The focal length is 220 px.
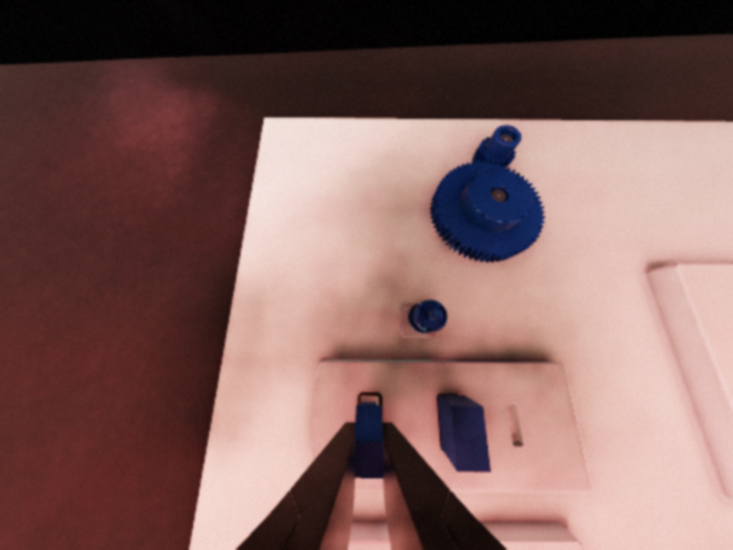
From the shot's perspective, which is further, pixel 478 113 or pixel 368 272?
pixel 478 113

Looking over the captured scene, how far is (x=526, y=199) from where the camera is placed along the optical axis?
0.370 ft

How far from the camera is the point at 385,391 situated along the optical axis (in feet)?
0.325

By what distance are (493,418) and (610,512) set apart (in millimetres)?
64

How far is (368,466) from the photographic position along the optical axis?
0.066 m

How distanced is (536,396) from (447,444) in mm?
48

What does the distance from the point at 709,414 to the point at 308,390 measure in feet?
0.611

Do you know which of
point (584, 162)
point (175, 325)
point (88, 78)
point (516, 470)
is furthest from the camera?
point (88, 78)

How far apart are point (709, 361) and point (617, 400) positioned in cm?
4.1

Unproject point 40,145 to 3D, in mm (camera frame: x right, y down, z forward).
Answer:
(-232, -92, 155)

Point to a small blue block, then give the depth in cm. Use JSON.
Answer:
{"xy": [367, 469], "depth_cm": 6.6}

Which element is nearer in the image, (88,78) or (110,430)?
(110,430)

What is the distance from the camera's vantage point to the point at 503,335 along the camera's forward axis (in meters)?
0.114

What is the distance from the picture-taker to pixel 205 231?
0.450 ft

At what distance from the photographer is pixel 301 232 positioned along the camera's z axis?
130 mm

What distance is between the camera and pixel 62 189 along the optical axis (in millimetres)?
145

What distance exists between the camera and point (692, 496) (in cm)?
9.6

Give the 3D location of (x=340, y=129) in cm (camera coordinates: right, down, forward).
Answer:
(-1.8, -10.1, 15.1)

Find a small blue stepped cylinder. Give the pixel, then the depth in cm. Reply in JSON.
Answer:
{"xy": [434, 312], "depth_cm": 8.4}
